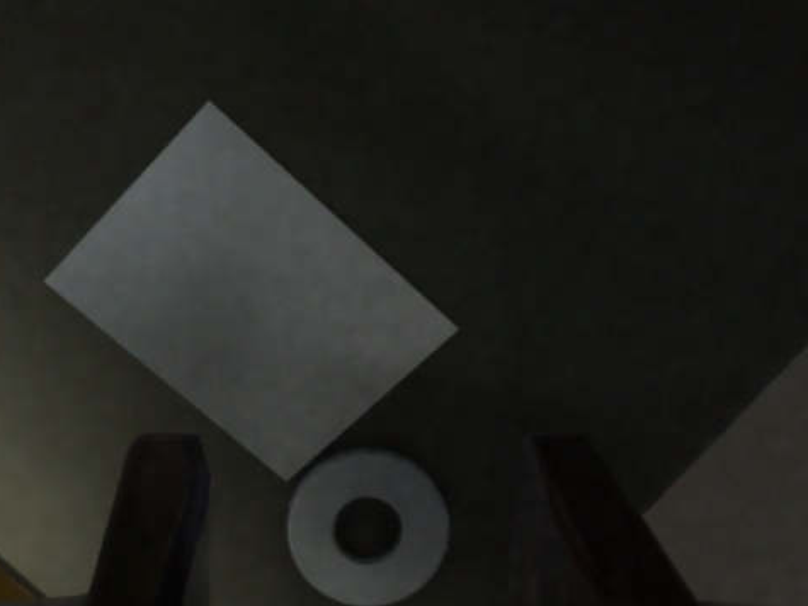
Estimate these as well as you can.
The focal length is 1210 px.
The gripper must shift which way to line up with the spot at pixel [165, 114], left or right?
left
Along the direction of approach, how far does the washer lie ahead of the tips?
around 22 millimeters
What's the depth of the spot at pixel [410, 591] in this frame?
around 148 millimeters
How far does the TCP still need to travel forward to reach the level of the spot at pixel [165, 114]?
around 37 millimeters
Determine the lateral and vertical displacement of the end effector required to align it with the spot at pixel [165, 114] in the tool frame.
left: 21 millimeters and up: 34 millimeters
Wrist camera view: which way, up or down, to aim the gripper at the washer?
down
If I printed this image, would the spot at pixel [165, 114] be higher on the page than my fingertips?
yes
